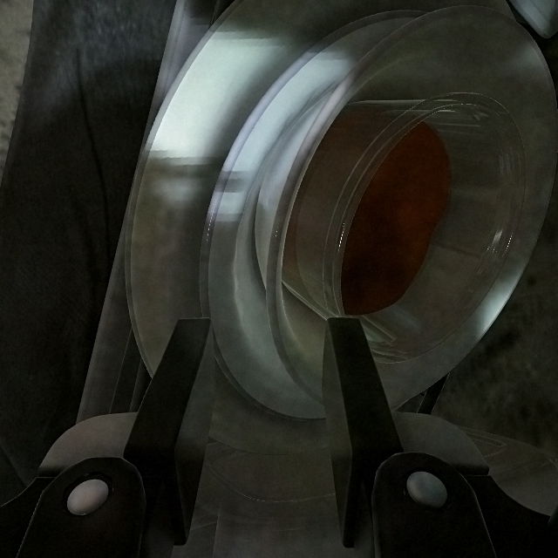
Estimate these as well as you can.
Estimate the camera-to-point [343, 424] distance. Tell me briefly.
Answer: Point [343, 424] lies at roughly 0.064 meters from the camera.
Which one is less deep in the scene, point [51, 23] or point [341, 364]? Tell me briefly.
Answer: Of point [51, 23] and point [341, 364], nearest the camera position is point [341, 364].
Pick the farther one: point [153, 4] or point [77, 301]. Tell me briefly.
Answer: Of point [153, 4] and point [77, 301], the more remote from the camera is point [77, 301].
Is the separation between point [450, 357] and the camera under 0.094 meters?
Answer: nope
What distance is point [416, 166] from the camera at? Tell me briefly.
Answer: Seen from the camera, point [416, 166] lies at a depth of 0.173 meters.
